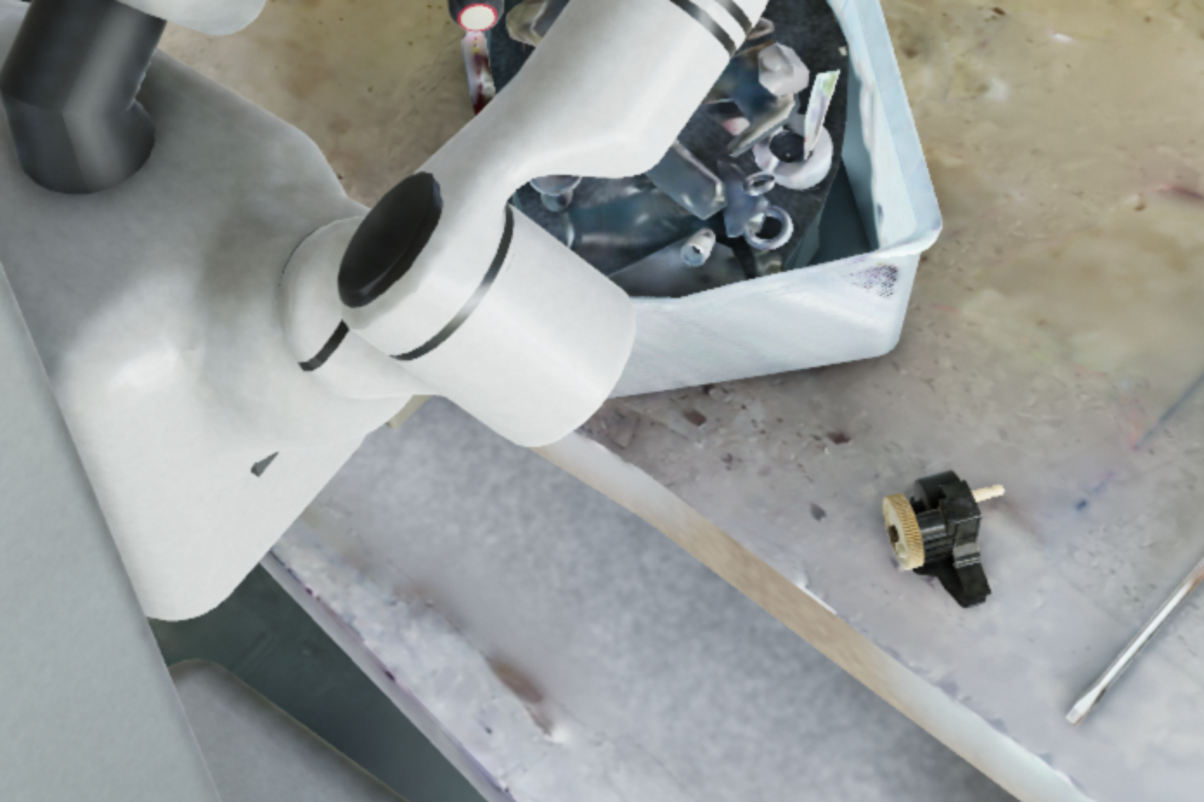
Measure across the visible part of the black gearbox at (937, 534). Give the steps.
Actual size: about 7.5 cm
Edge pixels: (919, 478), (962, 607)
Apparent size = sqrt((962 - 919)^2 + (607 - 478)^2) = 136 px
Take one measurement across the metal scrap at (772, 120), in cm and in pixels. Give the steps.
Actual size: about 6.4 cm
Edge pixels: (754, 157), (802, 61)
Apparent size = sqrt((802 - 754)^2 + (157 - 61)^2) = 107 px
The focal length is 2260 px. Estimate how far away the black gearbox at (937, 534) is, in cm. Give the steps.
Distance = focal length * actual size / apparent size = 2260 * 7.5 / 136 = 124.6 cm
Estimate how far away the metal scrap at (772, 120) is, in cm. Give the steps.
Distance = focal length * actual size / apparent size = 2260 * 6.4 / 107 = 135.2 cm
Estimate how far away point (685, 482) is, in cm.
133.5
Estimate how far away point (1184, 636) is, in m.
1.254
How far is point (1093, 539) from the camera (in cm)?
129.4
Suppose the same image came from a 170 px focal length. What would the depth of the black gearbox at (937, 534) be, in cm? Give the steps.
Distance = focal length * actual size / apparent size = 170 * 7.5 / 136 = 9.4 cm
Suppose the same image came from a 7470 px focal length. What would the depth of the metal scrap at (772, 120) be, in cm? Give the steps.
Distance = focal length * actual size / apparent size = 7470 * 6.4 / 107 = 446.8 cm
